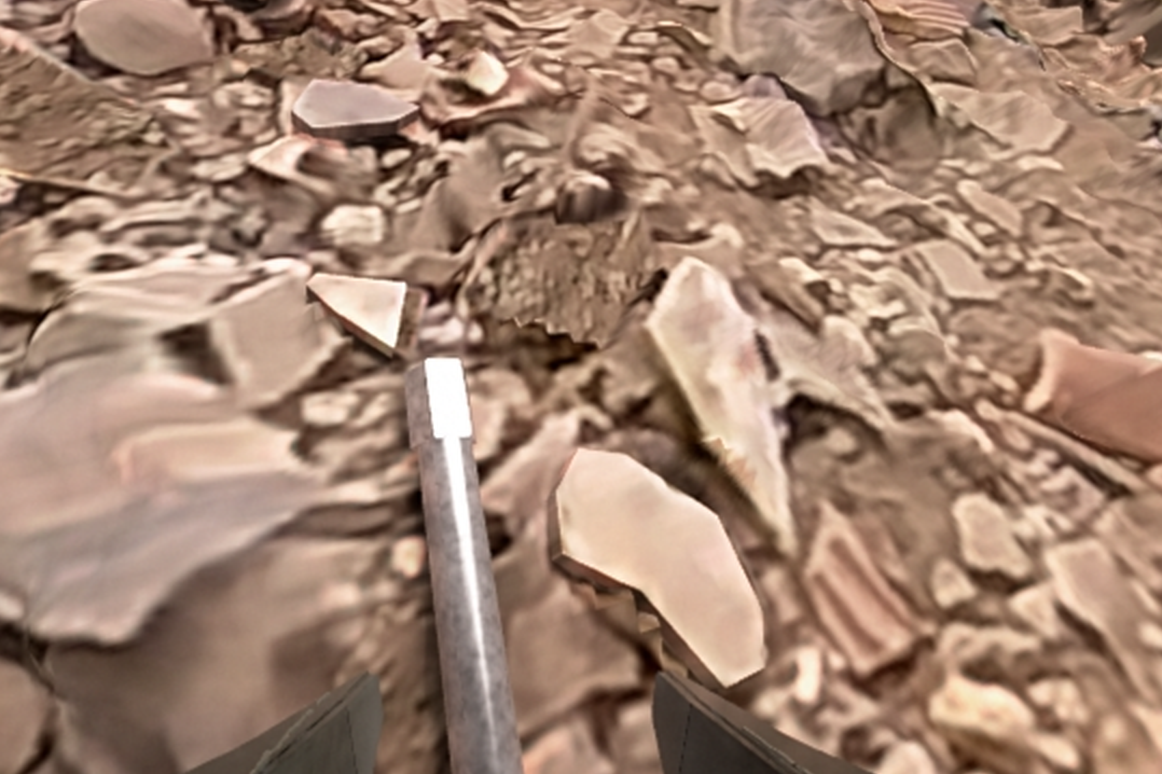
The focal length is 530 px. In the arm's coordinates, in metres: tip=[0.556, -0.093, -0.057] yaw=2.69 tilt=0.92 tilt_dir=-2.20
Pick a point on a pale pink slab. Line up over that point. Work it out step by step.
Pale pink slab: at (609, 535)
Going straight down, the gripper lands at: (486, 661)
Error right in the picture ≈ 0.032 m
Error up in the picture ≈ 0.028 m
Picture right, in the arm's axes = (cos(yaw), sin(yaw)) = (cos(2.69), sin(2.69)) = (-0.900, 0.436)
Picture up, in the arm's axes = (-sin(yaw), cos(yaw)) = (-0.436, -0.900)
Move = error right × picture right + error up × picture up = 0.032 × (-0.900, 0.436) + 0.028 × (-0.436, -0.900) = (-0.041, -0.011) m
Target = tip + move = (0.556, -0.093) + (-0.041, -0.011) = (0.515, -0.104) m
Distance to move = √((-0.041)² + (-0.011)²) = 0.042 m
Lined up before the move (within 0.02 m)? 0.042 ≥ 0.02, so no
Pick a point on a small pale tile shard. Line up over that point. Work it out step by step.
Small pale tile shard: at (352, 305)
Going straight down, the gripper lands at: (486, 661)
Error right in the picture ≈ -0.043 m
Error up in the picture ≈ 0.091 m
Picture right, in the arm's axes = (cos(yaw), sin(yaw)) = (cos(2.69), sin(2.69)) = (-0.900, 0.436)
Picture up, in the arm's axes = (-sin(yaw), cos(yaw)) = (-0.436, -0.900)
Move = error right × picture right + error up × picture up = -0.043 × (-0.900, 0.436) + 0.091 × (-0.436, -0.900) = (-0.001, -0.101) m
Target = tip + move = (0.556, -0.093) + (-0.001, -0.101) = (0.555, -0.194) m
Distance to move = √((-0.001)² + (-0.101)²) = 0.101 m
Lined up before the move (within 0.02 m)? 0.101 ≥ 0.02, so no
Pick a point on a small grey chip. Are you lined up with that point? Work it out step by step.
Small grey chip: at (326, 100)
Going straight down, the gripper lands at: (486, 661)
Error right in the picture ≈ -0.068 m
Error up in the picture ≈ 0.179 m
Picture right, in the arm's axes = (cos(yaw), sin(yaw)) = (cos(2.69), sin(2.69)) = (-0.900, 0.436)
Picture up, in the arm's axes = (-sin(yaw), cos(yaw)) = (-0.436, -0.900)
Move = error right × picture right + error up × picture up = -0.068 × (-0.900, 0.436) + 0.179 × (-0.436, -0.900) = (-0.017, -0.191) m
Target = tip + move = (0.556, -0.093) + (-0.017, -0.191) = (0.539, -0.284) m
Distance to move = √((-0.017)² + (-0.191)²) = 0.192 m
Lined up (within 0.02 m)? 0.192 ≥ 0.02, so no
